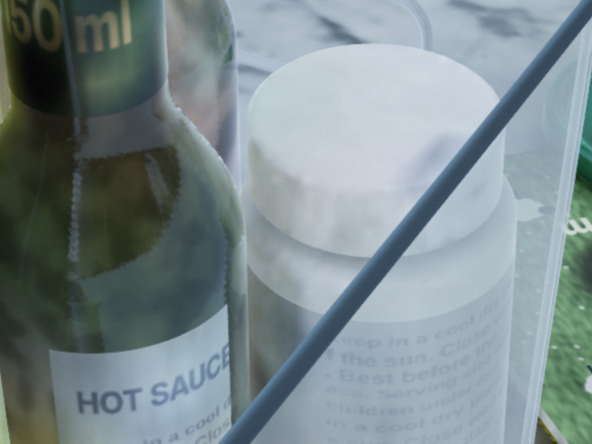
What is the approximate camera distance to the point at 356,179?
0.332 metres

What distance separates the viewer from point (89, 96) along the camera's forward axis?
11.60 inches

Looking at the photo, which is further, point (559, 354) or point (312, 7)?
point (312, 7)

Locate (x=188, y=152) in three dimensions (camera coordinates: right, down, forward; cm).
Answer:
(-1.7, -1.1, 31.2)

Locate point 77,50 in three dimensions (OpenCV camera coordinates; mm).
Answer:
(-33, -26, 290)

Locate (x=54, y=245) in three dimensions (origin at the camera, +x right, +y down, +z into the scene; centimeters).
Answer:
(-3.8, 0.4, 30.4)

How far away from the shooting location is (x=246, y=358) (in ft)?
1.111

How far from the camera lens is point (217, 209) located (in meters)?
0.315

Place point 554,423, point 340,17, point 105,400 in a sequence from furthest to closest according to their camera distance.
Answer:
point 340,17, point 554,423, point 105,400

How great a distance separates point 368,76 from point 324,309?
4.5cm

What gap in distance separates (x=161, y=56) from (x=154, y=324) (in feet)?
0.142

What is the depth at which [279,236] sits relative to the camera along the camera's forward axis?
347 mm

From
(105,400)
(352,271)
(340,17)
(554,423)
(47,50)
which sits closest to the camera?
(47,50)

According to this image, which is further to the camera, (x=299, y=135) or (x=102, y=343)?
(x=299, y=135)

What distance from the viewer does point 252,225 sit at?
35.2 cm

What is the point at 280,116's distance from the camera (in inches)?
13.66

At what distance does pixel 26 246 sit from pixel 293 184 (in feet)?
0.173

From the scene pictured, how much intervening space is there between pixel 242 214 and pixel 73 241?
3.4 centimetres

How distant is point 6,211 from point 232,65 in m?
0.075

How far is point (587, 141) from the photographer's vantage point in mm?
497

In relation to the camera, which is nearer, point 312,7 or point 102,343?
point 102,343

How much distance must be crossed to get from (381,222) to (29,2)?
0.079 m

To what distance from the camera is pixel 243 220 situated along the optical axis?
325 millimetres
